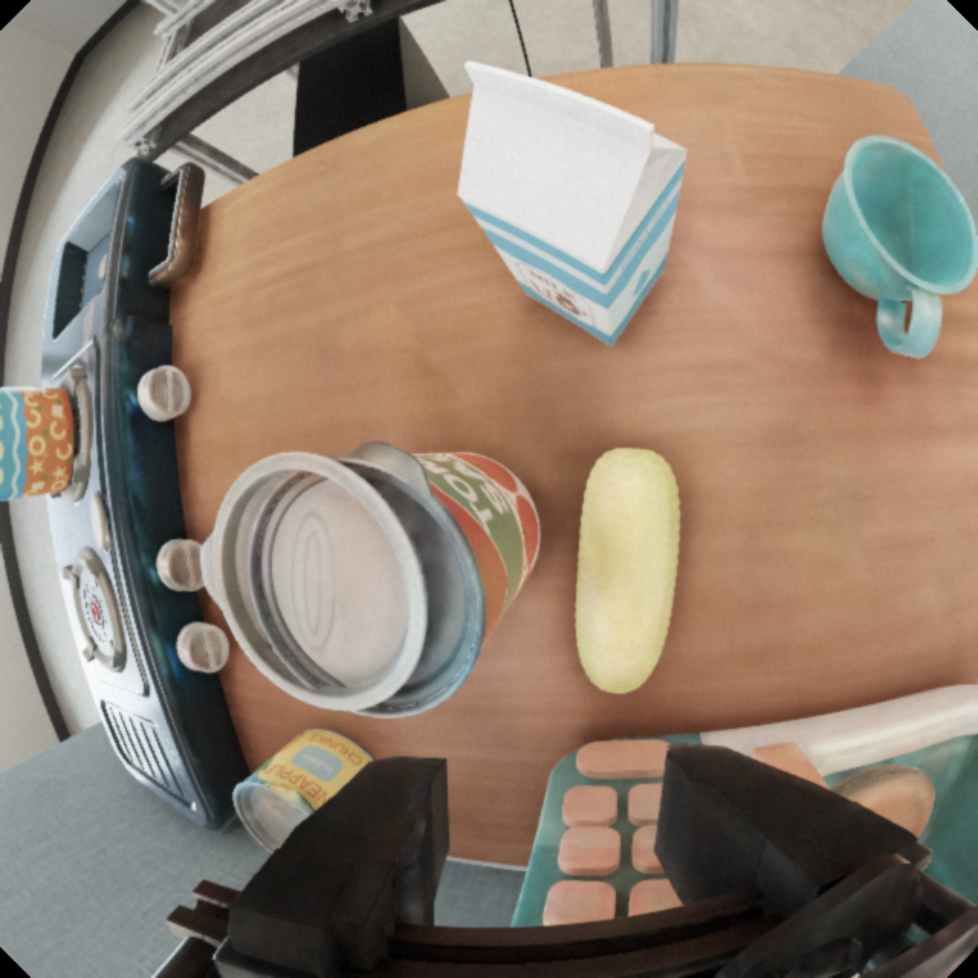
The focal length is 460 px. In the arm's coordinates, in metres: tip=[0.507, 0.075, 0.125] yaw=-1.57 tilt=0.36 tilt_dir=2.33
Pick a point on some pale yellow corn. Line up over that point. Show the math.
Pale yellow corn: at (625, 607)
Spot straight below the gripper: (586, 645)
Offset right in the picture ≈ 0.011 m
Offset up in the picture ≈ 0.016 m
Picture right, in the arm's axes = (cos(yaw), sin(yaw)) = (cos(-1.57), sin(-1.57)) = (0.001, -1.000)
Picture up, in the arm's axes = (-sin(yaw), cos(yaw)) = (1.000, 0.001)
Move = offset right * picture right + offset up * picture up = 0.011 * (0.001, -1.000) + 0.016 * (1.000, 0.001) = (0.016, -0.011) m
Goal = tip + move = (0.507, 0.075) + (0.016, -0.011) = (0.523, 0.064) m
Length of the move = sqrt(0.016^2 + (-0.011)^2) = 0.019 m
Lined up already (within 0.02 m)? 0.019 < 0.02, so yes
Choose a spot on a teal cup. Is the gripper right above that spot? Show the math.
Teal cup: at (906, 207)
Spot straight below the gripper: (586, 645)
Offset right in the picture ≈ 0.133 m
Offset up in the picture ≈ 0.164 m
Picture right, in the arm's axes = (cos(yaw), sin(yaw)) = (cos(-1.57), sin(-1.57)) = (0.001, -1.000)
Picture up, in the arm's axes = (-sin(yaw), cos(yaw)) = (1.000, 0.001)
Move = offset right * picture right + offset up * picture up = 0.133 * (0.001, -1.000) + 0.164 * (1.000, 0.001) = (0.164, -0.133) m
Goal = tip + move = (0.507, 0.075) + (0.164, -0.133) = (0.671, -0.058) m
Length of the move = sqrt(0.164^2 + (-0.133)^2) = 0.211 m
Lined up (within 0.02 m)? 0.211 >= 0.02, so no
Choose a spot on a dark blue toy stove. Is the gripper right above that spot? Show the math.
Dark blue toy stove: at (156, 569)
Spot straight below the gripper: (586, 645)
Offset right in the picture ≈ -0.212 m
Offset up in the picture ≈ 0.004 m
Picture right, in the arm's axes = (cos(yaw), sin(yaw)) = (cos(-1.57), sin(-1.57)) = (0.001, -1.000)
Picture up, in the arm's axes = (-sin(yaw), cos(yaw)) = (1.000, 0.001)
Move = offset right * picture right + offset up * picture up = -0.212 * (0.001, -1.000) + 0.004 * (1.000, 0.001) = (0.004, 0.212) m
Goal = tip + move = (0.507, 0.075) + (0.004, 0.212) = (0.511, 0.287) m
Length of the move = sqrt(0.004^2 + 0.212^2) = 0.212 m
Lined up (within 0.02 m)? 0.212 >= 0.02, so no
